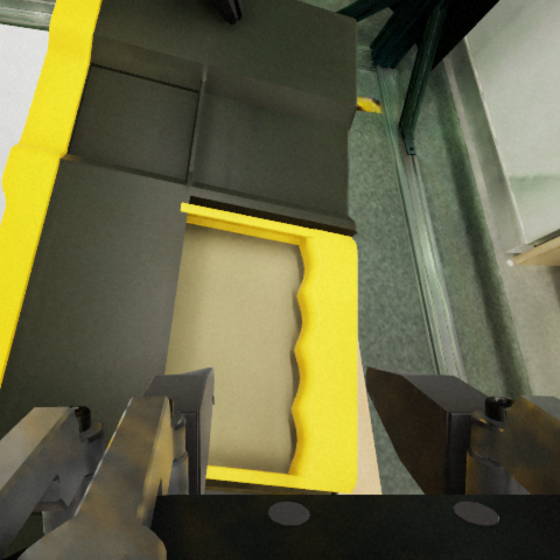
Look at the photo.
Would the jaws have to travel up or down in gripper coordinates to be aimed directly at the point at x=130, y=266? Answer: up
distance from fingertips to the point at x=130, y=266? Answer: roughly 7.7 centimeters
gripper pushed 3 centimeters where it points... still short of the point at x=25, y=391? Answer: no
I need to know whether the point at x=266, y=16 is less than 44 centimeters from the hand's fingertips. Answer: yes
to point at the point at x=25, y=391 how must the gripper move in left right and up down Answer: left: 8.8 centimeters / down: 1.1 centimeters
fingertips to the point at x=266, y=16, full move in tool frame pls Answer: left: 0.1 centimeters / up: 15.7 centimeters / forward: 11.5 centimeters
